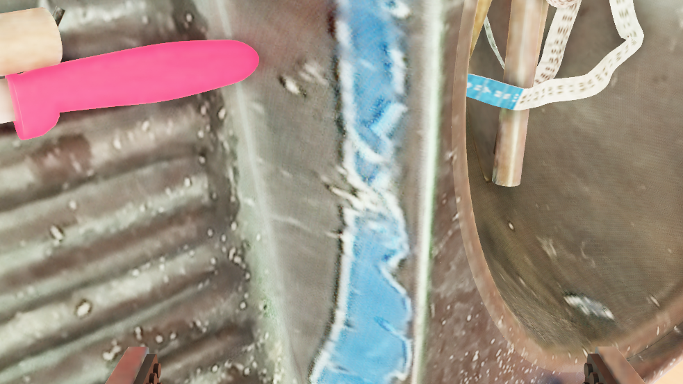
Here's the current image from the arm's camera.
1. How far away does the spot at column 301, row 243 sit from the point where this was shot?
About 344 mm from the camera.
2. Depth reading at the spot at column 76, row 39?
It's roughly 286 mm from the lens.
3. What depth does the camera see the spot at column 574, row 145 at?
Approximately 618 mm.
4. Work out how far the spot at column 619, row 237 is from the camera's viewpoint.
Approximately 576 mm.
